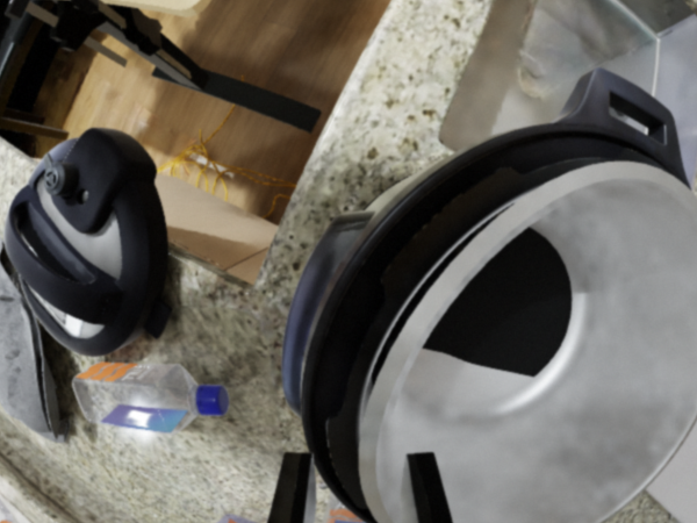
Query: Estimate depth: the spot at x=439, y=441.
1) 203 mm 2) 380 mm
Result: 1
Query: Find the gripper-frame vertical offset from the pointing axis to the spot at x=307, y=303.
1) 32 mm up 2) 32 mm down
Result: 1
Query: Measure how far the cooker lid seen at x=79, y=287 is from the gripper's fingertips.
1) 552 mm 2) 271 mm 3) 133 mm
Result: 2
Query: Please say distance from gripper finger tip until the water bottle seen at x=138, y=387.
1) 148 mm 2) 281 mm
Result: 2
Query: In the image seen by the wrist camera, must the arm shift upward or downward to aim at the spot at x=561, y=120?
1) down 2) up
Result: 2
Query: Tell me whether the spot at x=439, y=441 sits left of the fingers.
1) Yes 2) No
Result: 2
Query: Is the spot at x=307, y=303 on the left or right of the gripper as seen in the photo?
1) right 2) left
Result: 2
Query: Which way must you shift to be aligned with the spot at x=561, y=120: left or right?
1) right 2) left
Result: 1
